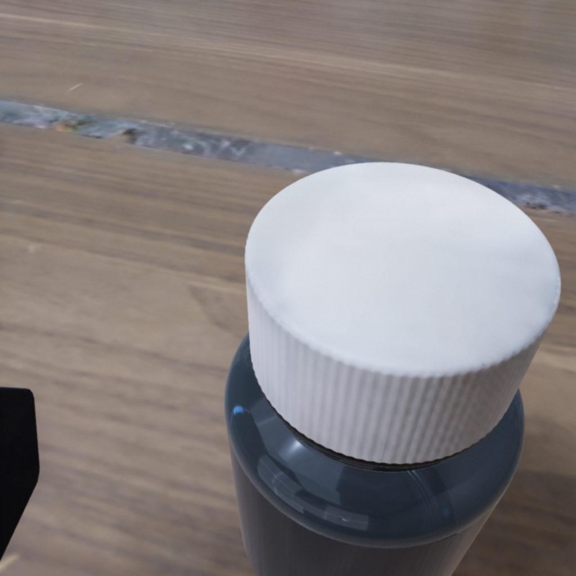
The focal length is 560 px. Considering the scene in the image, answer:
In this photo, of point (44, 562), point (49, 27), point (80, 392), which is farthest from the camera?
point (49, 27)

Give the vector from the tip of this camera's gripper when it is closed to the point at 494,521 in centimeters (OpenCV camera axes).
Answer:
(3.9, 3.0, 4.0)

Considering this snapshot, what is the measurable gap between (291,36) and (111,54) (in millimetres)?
98

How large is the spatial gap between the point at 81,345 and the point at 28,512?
0.048 meters

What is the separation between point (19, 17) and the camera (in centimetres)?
33.2

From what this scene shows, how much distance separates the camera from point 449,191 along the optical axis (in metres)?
0.075

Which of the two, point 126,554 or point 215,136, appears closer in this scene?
point 126,554

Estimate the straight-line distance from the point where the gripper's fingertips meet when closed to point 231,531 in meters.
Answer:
0.053

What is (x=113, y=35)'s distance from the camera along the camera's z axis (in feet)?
1.031

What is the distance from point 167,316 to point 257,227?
104 mm

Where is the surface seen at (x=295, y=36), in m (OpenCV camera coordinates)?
(0.004, -0.140, 0.314)

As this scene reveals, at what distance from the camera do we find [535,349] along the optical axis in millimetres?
61

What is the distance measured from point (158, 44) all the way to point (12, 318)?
0.198 meters

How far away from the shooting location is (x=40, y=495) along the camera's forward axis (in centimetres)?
12.9

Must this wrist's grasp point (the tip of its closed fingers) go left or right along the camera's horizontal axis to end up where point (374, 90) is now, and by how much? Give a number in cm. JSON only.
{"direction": "right", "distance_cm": 3.5}

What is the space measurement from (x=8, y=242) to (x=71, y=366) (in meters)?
0.063

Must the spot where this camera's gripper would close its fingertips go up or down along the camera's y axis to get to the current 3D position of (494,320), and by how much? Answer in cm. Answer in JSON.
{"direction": "up", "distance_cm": 1.8}

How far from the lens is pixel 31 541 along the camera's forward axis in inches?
4.80

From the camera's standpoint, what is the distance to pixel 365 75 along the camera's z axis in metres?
0.280

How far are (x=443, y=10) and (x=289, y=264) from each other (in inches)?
13.25

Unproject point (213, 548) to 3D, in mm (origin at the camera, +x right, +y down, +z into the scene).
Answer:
(-16, 56, 121)

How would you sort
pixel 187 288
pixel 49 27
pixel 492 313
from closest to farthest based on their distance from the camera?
pixel 492 313 < pixel 187 288 < pixel 49 27

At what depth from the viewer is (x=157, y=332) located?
163mm

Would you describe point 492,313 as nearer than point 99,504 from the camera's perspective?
Yes

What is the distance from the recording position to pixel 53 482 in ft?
0.430

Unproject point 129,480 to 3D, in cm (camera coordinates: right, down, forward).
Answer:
(-3.7, 4.5, 13.2)
